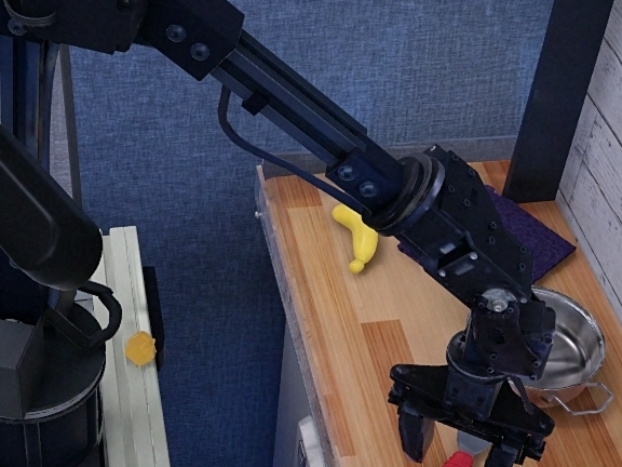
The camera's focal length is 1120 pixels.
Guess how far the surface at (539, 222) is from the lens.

Roughly 37.4 inches.

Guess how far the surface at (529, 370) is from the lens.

The depth is 24.3 inches.

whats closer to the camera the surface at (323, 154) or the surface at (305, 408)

That's the surface at (323, 154).

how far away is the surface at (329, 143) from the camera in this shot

Estimated at 21.9 inches.

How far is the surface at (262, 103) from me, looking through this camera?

21.0 inches from the camera.

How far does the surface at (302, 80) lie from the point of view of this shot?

The surface at (302, 80) sits about 21.5 inches away.

